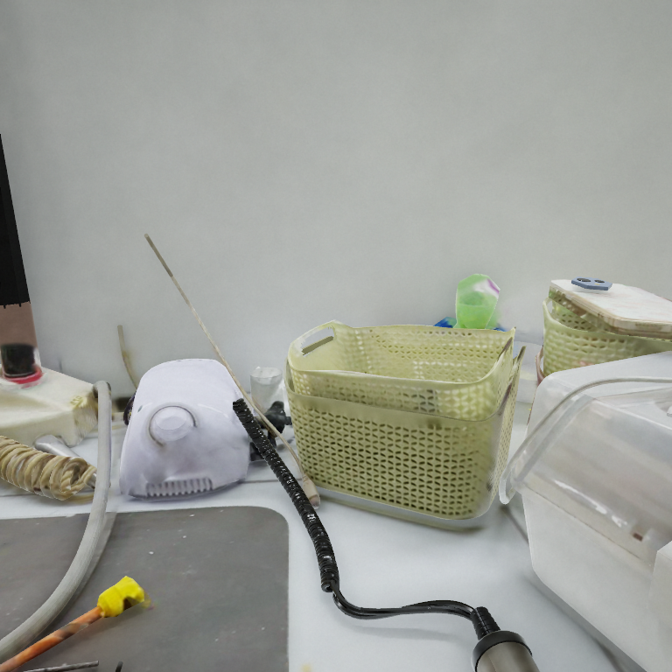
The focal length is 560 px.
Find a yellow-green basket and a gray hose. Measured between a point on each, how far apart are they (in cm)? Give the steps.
Yellow-green basket: pixel (388, 463), depth ≈ 38.4 cm
Gray hose: pixel (31, 626), depth ≈ 27.8 cm
Offset in the image plane ≈ 19.6 cm
Depth offset = 38.4 - 27.8 = 10.6 cm
Total distance = √(offset in the image plane² + depth offset²) = √(19.6² + 10.6²) = 22.3 cm
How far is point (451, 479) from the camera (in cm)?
36.6
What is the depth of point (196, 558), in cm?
34.6
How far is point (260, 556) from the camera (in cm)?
34.7
